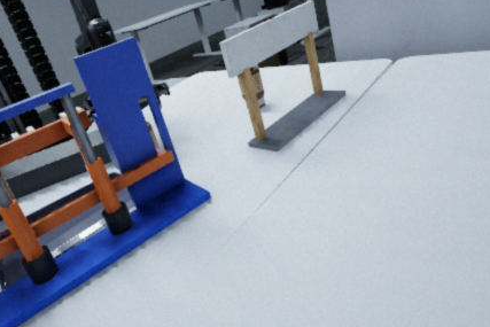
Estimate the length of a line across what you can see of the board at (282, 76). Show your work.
Actual size: about 18.4 cm
Opposite edges: (259, 24), (305, 128)
Size in the image = sqrt((305 - 259)^2 + (128 - 24)^2) = 114 px
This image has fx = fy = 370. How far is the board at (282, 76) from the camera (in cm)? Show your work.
Depth = focal length * actual size / size in the image = 370 * 18.4 / 114 = 59.7 cm
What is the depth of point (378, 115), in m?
0.58
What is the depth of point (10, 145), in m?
0.44
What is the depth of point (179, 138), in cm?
72.6
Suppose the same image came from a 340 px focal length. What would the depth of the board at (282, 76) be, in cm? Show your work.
Depth = focal length * actual size / size in the image = 340 * 18.4 / 114 = 54.9 cm
